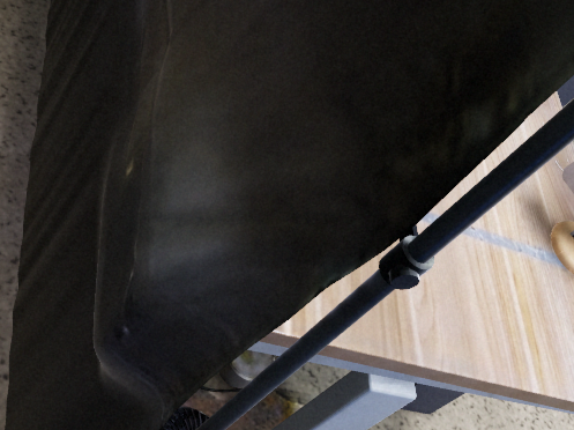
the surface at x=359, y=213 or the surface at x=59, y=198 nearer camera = the surface at x=359, y=213
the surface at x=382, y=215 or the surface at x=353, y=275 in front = the surface at x=382, y=215
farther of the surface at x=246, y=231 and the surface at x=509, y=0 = the surface at x=246, y=231
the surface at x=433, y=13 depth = 61.2 cm
